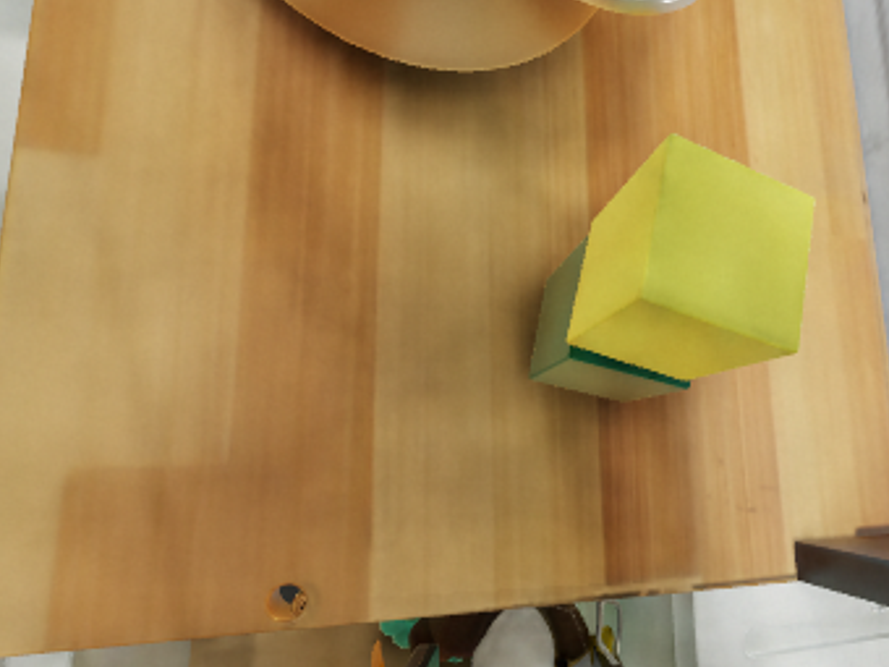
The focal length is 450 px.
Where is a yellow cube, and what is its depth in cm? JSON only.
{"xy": [696, 291], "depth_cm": 6.8}
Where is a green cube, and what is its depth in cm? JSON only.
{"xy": [587, 367], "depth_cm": 9.8}
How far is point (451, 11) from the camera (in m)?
0.10
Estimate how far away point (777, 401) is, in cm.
14.3
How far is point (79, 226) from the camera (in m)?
0.10
